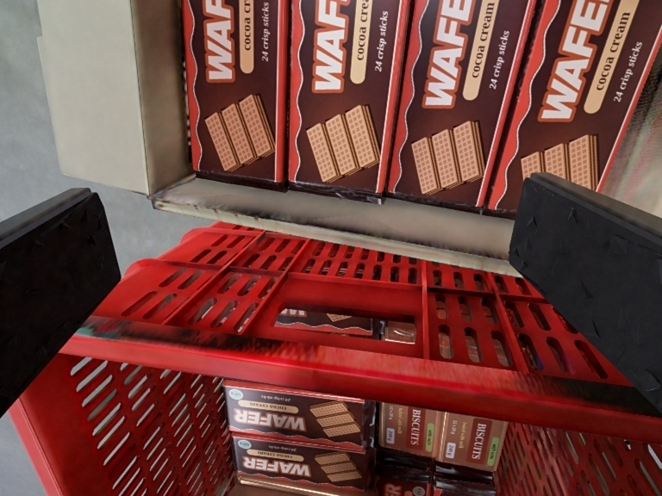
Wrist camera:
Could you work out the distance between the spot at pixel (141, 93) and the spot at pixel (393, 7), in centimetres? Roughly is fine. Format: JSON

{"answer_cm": 19}

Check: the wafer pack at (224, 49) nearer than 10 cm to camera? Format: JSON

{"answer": false}

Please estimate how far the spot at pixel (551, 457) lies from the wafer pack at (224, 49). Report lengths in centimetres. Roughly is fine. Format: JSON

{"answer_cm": 47}

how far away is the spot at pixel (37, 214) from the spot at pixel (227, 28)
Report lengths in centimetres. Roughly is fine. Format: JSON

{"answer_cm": 28}

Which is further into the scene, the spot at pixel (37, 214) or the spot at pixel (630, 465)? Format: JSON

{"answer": "spot at pixel (630, 465)"}

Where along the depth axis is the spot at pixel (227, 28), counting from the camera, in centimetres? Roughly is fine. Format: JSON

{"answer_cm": 30}

